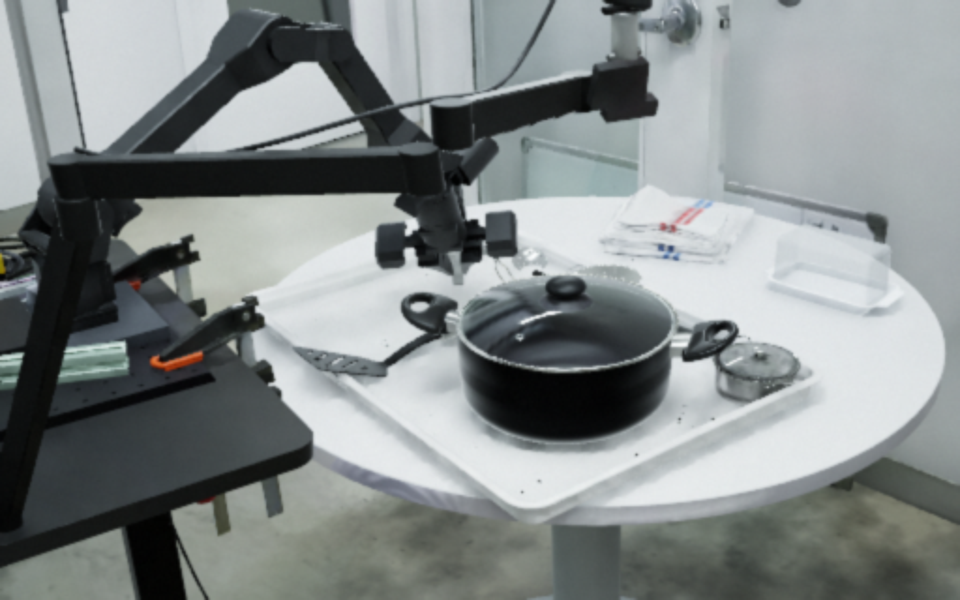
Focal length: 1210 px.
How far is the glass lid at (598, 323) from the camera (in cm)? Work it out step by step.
Actual span ≈ 24.5 cm
Edge pixels: (456, 323), (678, 323)
Span in pixels = 678 - 456 = 222 px
Distance from the camera = focal length × actual span / span in pixels = 1210 × 24.5 / 222 = 133.5 cm
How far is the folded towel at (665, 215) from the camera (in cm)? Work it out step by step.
Actual span ≈ 16.8 cm
Edge pixels: (615, 210), (725, 222)
Span in pixels = √((725 - 615)² + (222 - 210)²) = 111 px
Distance from the camera = focal length × actual span / span in pixels = 1210 × 16.8 / 111 = 183.1 cm
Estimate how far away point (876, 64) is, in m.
2.18
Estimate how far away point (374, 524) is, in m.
2.43
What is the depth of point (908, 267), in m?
2.26
